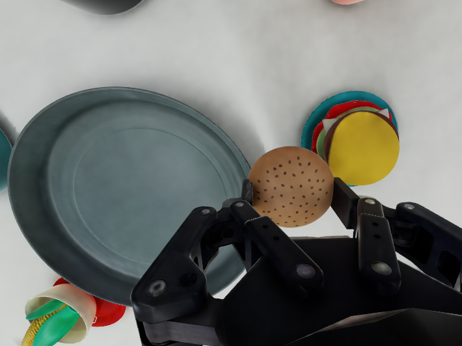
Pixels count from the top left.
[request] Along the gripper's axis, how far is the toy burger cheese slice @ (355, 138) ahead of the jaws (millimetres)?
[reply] approx. 23 mm
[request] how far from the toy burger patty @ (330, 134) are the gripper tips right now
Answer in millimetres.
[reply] approx. 60 mm
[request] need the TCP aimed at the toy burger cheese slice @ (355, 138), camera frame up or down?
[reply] up
